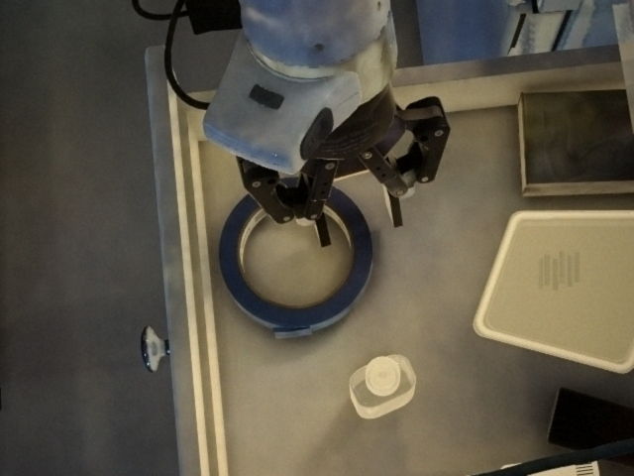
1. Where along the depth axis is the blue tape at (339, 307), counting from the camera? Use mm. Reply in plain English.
The camera is separated from the blue tape at (339, 307) by 1108 mm.
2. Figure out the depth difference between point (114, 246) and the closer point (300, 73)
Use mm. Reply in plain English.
The additional distance from the camera to point (114, 246), beyond point (300, 73), is 995 mm.
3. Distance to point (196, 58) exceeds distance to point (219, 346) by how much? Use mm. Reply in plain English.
The distance from the camera to point (196, 58) minus the distance to point (219, 346) comes out to 834 mm.
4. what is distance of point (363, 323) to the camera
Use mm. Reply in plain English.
Point (363, 323) is at a depth of 1132 mm.
